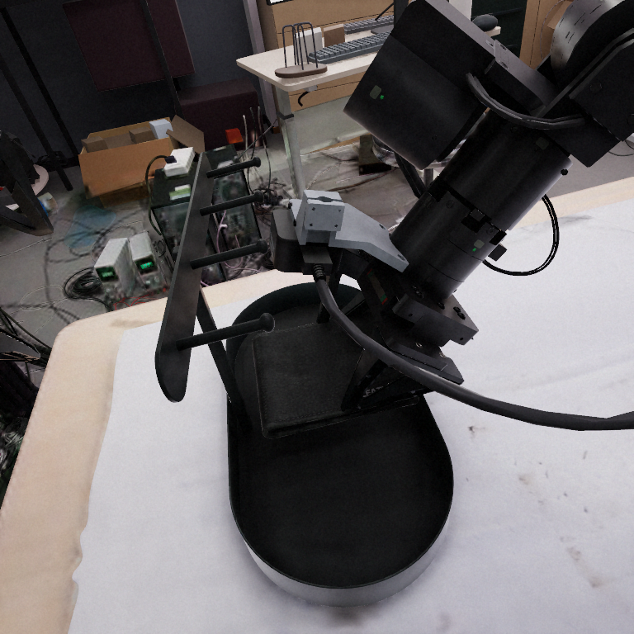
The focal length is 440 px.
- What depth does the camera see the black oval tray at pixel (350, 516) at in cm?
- 30.6 cm
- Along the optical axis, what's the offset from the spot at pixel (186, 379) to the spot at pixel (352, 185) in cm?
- 198.2 cm
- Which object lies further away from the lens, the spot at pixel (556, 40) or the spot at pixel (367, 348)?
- the spot at pixel (556, 40)
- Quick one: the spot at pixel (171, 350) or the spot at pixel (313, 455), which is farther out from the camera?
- the spot at pixel (313, 455)
